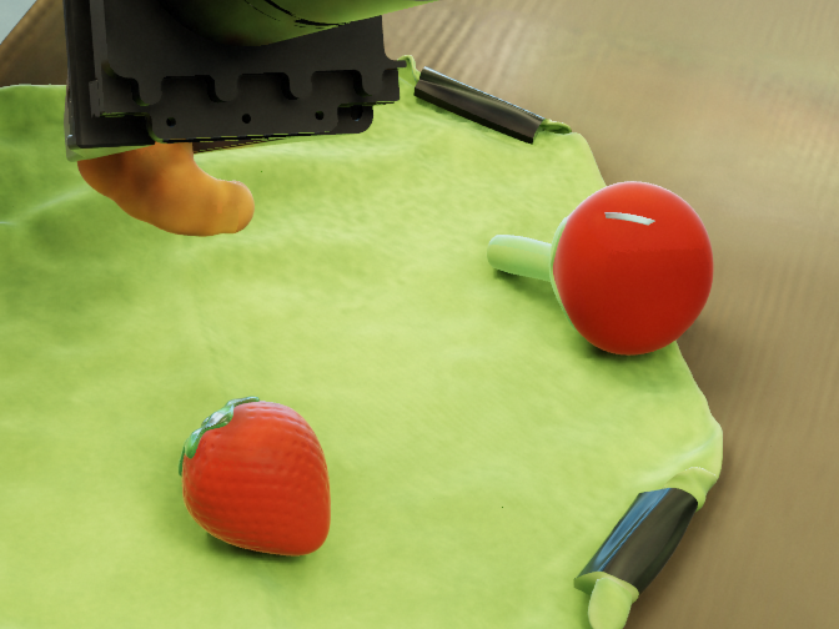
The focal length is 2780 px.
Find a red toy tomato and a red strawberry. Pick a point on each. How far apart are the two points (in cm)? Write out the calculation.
Red toy tomato: pixel (631, 280), depth ≈ 83.5 cm
Red strawberry: pixel (234, 463), depth ≈ 74.5 cm
Gap in the image plane ≈ 11.7 cm
Depth gap = 83.5 - 74.5 = 9.0 cm
Straight-line distance = √(gap in the image plane² + depth gap²) = √(11.7² + 9.0²) = 14.8 cm
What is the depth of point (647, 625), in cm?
77.0
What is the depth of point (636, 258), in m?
0.83
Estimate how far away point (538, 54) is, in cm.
100.6
